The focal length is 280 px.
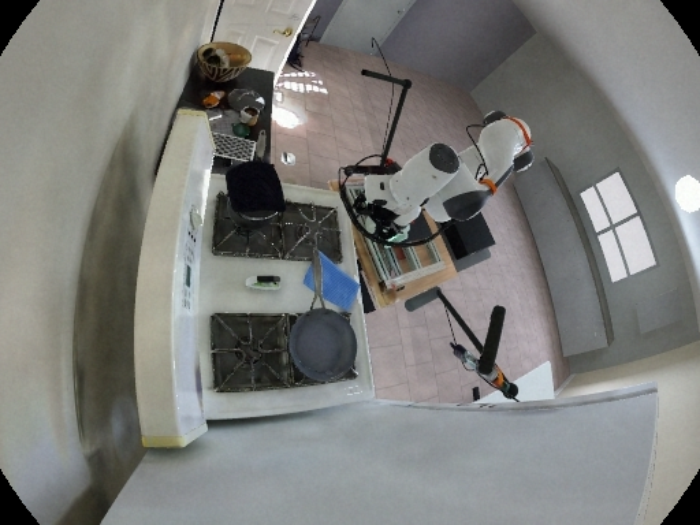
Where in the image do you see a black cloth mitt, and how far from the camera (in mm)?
[261, 183], 724 mm

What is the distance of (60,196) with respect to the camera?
0.879ft

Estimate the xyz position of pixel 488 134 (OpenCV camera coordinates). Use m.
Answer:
(0.361, -0.333, 0.615)

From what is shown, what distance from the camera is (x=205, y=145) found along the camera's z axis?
0.630m

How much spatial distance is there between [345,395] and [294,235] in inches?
21.63

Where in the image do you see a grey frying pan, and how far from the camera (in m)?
(324, 338), 0.797 m

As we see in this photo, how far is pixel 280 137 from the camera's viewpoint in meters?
2.221

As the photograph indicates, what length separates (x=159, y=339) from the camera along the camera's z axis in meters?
0.396

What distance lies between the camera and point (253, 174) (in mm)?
728

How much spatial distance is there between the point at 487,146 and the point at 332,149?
2.046 metres

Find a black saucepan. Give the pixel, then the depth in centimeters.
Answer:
[233, 213], 73.5 centimeters

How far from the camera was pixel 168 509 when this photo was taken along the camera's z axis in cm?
17.9

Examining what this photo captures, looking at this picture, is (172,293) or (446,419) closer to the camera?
(172,293)

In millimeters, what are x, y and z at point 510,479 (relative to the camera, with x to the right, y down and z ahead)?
(176, 238, 206)

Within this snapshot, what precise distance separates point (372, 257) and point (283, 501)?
97.5cm

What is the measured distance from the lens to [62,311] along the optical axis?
0.289 meters

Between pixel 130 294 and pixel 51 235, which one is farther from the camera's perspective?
pixel 130 294

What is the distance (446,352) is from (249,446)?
6.931 feet

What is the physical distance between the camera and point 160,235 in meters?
0.455

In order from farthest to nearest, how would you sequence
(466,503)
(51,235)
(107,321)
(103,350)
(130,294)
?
(130,294)
(107,321)
(103,350)
(51,235)
(466,503)

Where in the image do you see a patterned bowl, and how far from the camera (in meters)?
(222,73), 1.071 meters
